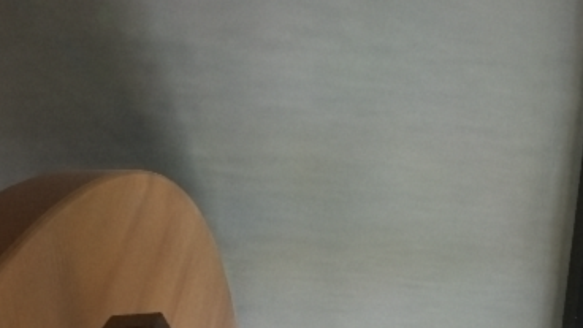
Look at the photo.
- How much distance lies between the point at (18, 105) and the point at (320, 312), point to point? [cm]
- Looks like 25.2 centimetres.
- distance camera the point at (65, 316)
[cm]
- Approximately 23.7 centimetres.
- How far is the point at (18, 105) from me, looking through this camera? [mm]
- Depth: 528 millimetres.
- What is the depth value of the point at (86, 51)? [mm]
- The depth is 511 millimetres.
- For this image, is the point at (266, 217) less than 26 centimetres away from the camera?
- No.
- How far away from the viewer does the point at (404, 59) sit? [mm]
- Maybe 492 millimetres.
